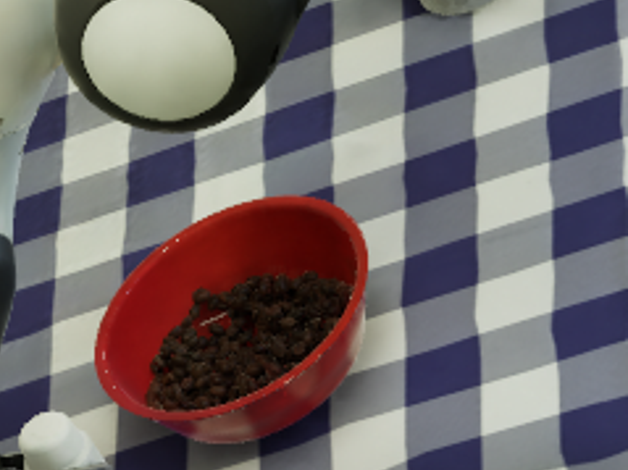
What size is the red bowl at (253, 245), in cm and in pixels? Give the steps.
True size ≈ 15.9 cm
Edges: (105, 392), (367, 261)
Size in the image = √((367 − 105)² + (392 − 261)²) = 293 px
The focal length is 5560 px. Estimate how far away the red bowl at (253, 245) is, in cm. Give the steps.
Distance from the camera = focal length × true size ÷ size in the image = 5560 × 15.9 ÷ 293 = 301.7 cm
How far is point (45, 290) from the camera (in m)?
3.194
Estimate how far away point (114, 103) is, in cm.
247.6
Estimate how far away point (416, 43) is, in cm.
318.0
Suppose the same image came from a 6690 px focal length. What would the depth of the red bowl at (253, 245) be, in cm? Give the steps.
Distance from the camera = focal length × true size ÷ size in the image = 6690 × 15.9 ÷ 293 = 363.0 cm
